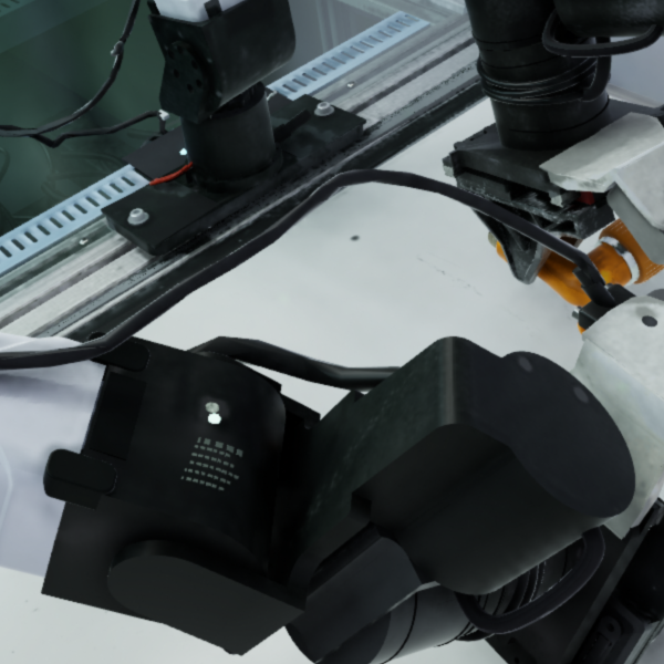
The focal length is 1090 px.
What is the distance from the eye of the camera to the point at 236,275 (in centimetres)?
72.6

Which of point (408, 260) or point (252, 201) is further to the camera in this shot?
point (252, 201)

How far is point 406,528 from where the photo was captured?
0.33 m

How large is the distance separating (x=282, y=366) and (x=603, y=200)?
0.709ft

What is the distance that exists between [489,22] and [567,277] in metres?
0.17

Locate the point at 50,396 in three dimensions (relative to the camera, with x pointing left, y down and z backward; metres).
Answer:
(0.085, 0.019, -0.325)

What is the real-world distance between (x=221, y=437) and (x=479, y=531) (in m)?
0.08

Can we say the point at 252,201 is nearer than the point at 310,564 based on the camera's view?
No

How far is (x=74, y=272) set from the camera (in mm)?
744

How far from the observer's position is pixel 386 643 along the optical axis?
0.35 meters

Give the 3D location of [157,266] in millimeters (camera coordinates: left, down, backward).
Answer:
(119, -45, -737)

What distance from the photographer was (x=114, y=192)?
0.81 m

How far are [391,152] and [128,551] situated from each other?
1.760 feet

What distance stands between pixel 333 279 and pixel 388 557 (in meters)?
0.39

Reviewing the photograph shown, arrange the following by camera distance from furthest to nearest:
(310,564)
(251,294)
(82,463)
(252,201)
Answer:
(252,201) > (251,294) > (310,564) > (82,463)

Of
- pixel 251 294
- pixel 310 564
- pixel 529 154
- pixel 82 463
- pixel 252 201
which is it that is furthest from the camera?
pixel 252 201

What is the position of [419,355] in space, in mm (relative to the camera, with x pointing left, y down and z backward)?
(-26, 7, -329)

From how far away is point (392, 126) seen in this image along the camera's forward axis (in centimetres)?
82.3

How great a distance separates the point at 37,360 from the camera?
32.3cm

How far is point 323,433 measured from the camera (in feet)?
1.17

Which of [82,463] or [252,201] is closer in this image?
[82,463]

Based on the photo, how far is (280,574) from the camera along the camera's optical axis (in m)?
0.34

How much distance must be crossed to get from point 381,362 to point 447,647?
0.19 meters
